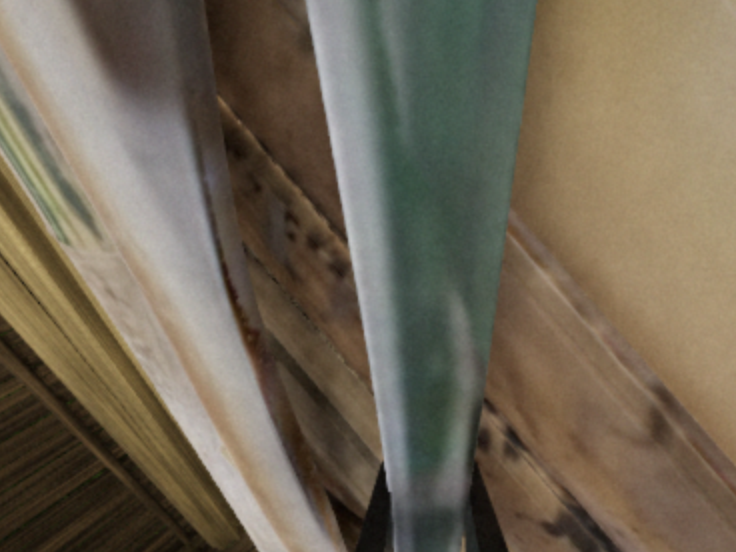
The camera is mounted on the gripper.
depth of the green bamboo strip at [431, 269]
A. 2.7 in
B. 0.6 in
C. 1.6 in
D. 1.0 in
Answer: A.
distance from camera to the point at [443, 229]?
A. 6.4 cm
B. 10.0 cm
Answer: A.
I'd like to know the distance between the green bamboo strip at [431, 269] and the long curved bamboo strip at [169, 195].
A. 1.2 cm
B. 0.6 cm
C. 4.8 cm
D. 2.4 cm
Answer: C.
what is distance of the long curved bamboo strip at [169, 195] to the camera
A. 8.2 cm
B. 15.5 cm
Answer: A.
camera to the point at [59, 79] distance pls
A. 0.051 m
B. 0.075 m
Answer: B.
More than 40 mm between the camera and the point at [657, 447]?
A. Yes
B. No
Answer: A.
